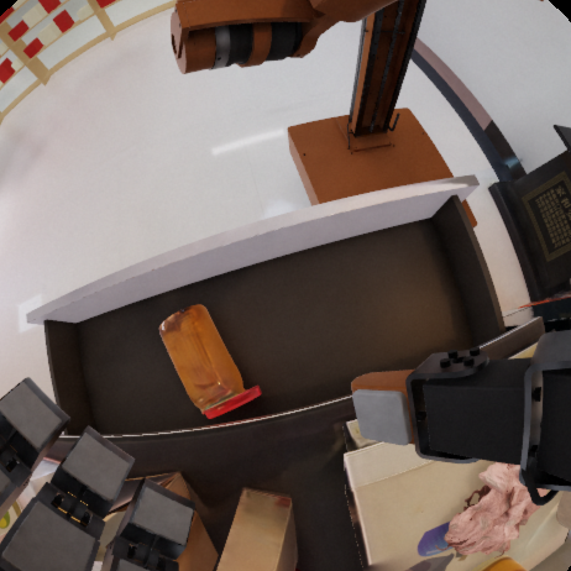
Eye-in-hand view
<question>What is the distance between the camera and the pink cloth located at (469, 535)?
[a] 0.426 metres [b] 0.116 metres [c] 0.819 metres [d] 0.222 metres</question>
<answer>b</answer>
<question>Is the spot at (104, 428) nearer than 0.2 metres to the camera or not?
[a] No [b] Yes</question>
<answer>a</answer>
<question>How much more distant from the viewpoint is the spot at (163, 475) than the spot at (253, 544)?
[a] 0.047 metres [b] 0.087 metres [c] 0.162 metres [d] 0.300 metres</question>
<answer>b</answer>
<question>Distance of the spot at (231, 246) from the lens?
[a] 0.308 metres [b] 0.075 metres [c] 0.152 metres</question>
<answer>a</answer>
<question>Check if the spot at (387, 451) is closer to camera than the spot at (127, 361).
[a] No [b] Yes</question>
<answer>b</answer>
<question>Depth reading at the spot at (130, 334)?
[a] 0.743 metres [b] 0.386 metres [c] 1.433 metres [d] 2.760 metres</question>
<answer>b</answer>
